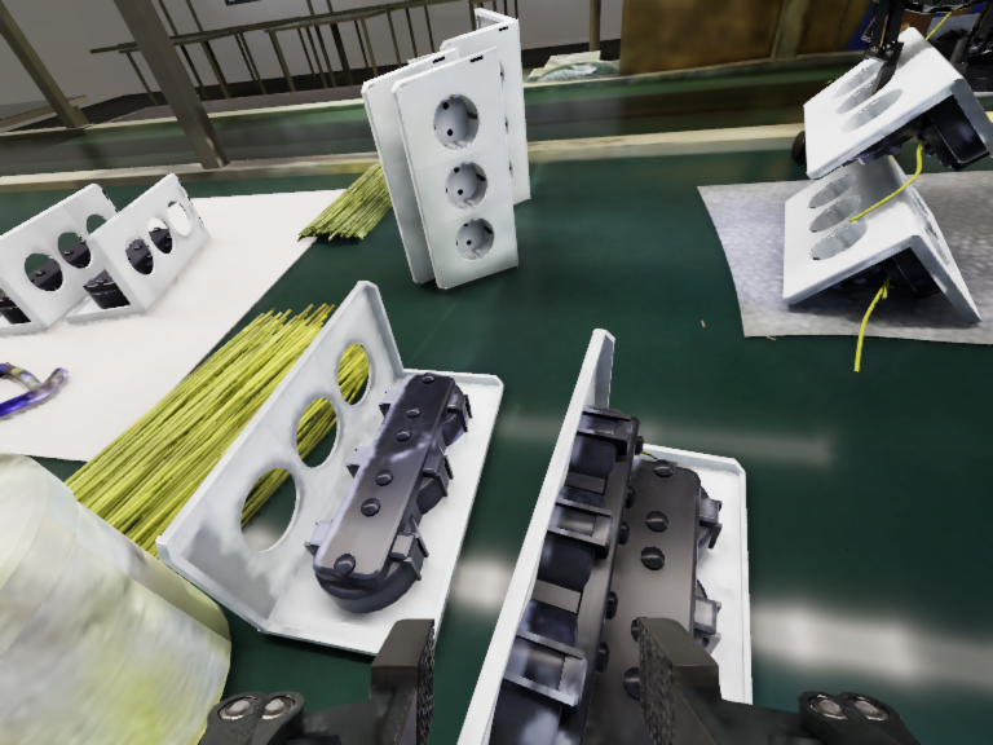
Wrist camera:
Relative to where the hand is now, is the socket assembly at (360,554) left or right?
Left
How much further along its pointing direction must the tool tip go to reach the level of the socket assembly at (360,554) (centimetres)?
About 12.9cm
What is the lateral distance, with direction, from the gripper tips to the point at (910,413) (centimetres)?
Right by 23.9cm
Work out how far left or right the point at (370,369) is from the claw. Use centimetres.
Left by 9.4cm
Please say whether the point at (210,655) lies to the right of the robot's hand. (yes/no)
No
